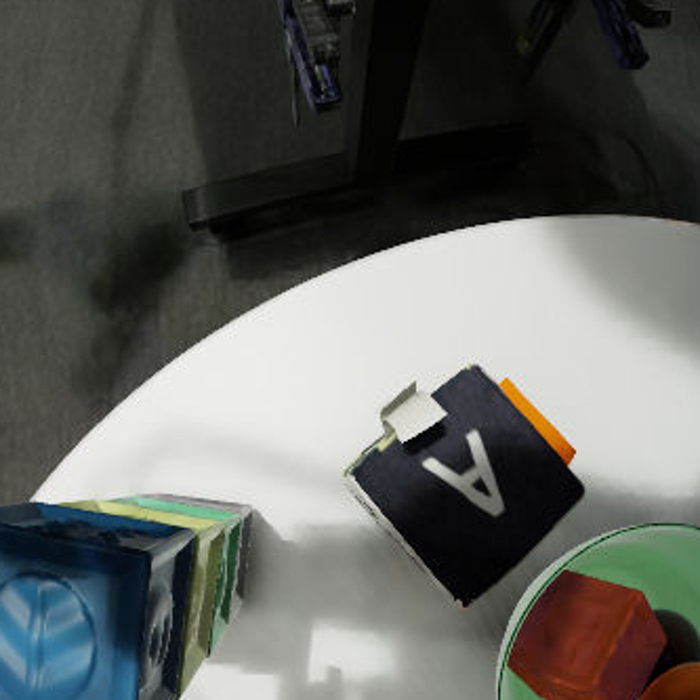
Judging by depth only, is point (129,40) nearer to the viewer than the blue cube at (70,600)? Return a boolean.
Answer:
False
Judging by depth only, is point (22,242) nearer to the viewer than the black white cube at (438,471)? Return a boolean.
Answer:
False
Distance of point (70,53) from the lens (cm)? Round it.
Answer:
The camera is 123 centimeters from point (70,53).
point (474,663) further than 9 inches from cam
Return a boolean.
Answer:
True
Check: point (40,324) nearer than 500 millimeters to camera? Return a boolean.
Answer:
False
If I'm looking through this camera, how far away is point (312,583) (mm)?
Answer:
I'd say 344 millimeters.
